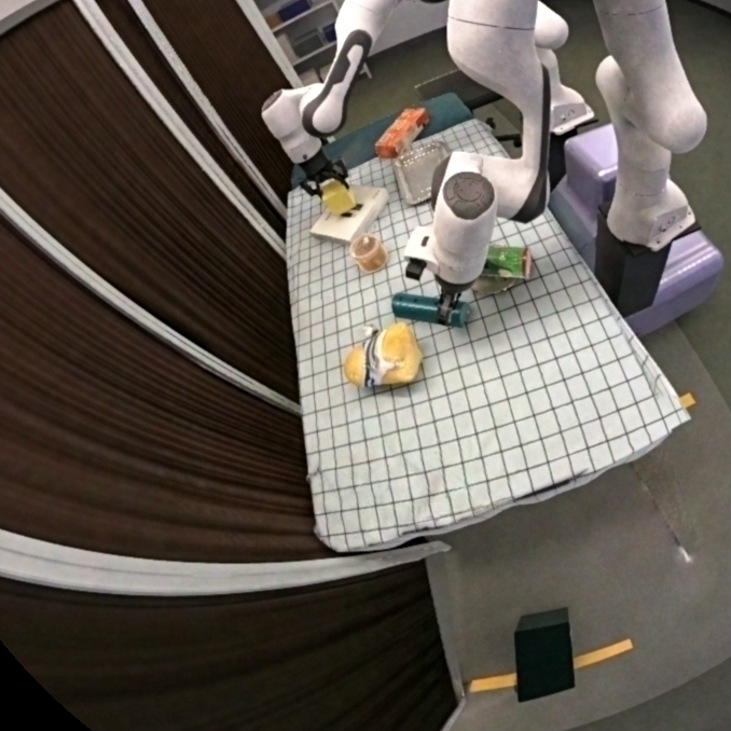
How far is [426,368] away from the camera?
2.593ft

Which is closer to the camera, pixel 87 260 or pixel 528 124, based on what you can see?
pixel 528 124

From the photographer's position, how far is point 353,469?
77.6cm

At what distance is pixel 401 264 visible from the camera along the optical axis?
0.928m

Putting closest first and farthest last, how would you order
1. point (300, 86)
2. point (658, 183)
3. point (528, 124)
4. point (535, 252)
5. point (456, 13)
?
point (456, 13) < point (528, 124) < point (658, 183) < point (535, 252) < point (300, 86)

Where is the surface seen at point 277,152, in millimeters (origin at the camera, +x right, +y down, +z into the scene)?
(-443, -951, 1552)

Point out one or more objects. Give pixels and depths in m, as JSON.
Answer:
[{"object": "orange snack package", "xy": [417, 122], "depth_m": 1.096}, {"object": "yellow plush toy", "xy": [381, 353], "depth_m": 0.707}, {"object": "black box", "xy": [539, 642], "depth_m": 0.873}]

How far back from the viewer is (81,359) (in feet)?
1.658

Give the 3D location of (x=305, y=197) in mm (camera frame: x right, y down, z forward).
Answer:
(-224, -569, 1236)

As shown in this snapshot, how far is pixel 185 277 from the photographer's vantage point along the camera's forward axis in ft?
2.703

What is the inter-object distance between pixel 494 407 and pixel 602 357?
0.228 metres

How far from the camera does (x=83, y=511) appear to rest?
0.359 metres

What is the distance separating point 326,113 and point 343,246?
41.5 centimetres

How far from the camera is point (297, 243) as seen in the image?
3.769 feet

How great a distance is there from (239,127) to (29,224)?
1128 millimetres

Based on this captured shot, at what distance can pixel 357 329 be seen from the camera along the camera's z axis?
35.87 inches

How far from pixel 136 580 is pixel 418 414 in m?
0.580
